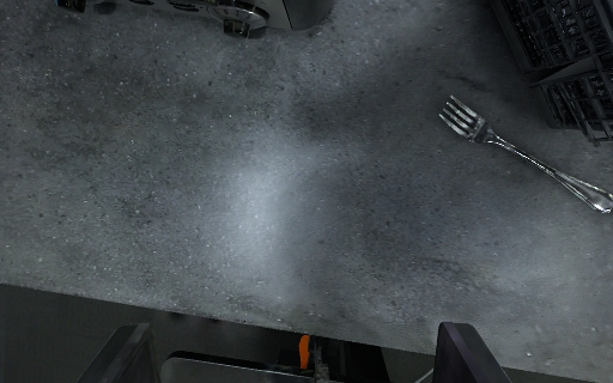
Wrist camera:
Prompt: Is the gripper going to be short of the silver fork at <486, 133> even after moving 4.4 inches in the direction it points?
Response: yes

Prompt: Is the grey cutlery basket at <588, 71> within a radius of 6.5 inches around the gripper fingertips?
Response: no

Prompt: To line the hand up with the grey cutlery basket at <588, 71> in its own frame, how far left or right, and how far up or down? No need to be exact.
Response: It's 8 inches to the right and 3 inches up.

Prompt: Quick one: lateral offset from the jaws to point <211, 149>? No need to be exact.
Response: For point <211, 149>: 4 inches to the left.

